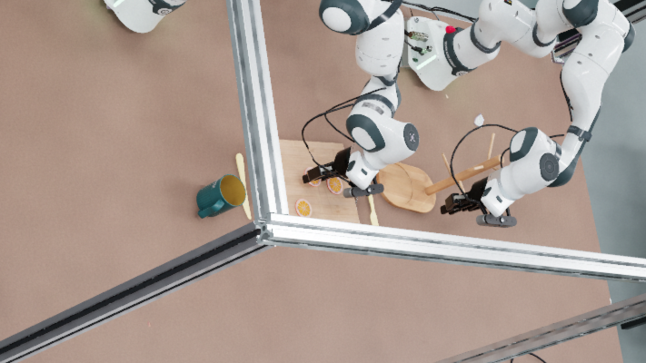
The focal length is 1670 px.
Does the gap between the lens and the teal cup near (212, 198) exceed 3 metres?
yes
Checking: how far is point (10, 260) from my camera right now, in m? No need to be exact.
Close to 3.7 metres.
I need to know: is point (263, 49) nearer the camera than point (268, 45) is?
yes
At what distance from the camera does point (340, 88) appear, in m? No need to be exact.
Roughly 4.6 metres.
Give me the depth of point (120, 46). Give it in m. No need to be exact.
Roughly 4.1 metres.
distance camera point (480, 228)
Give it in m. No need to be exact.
Maybe 4.8 metres.
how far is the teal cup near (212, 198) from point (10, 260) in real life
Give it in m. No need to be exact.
It's about 0.6 metres.
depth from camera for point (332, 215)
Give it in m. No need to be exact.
Estimated at 4.4 metres.
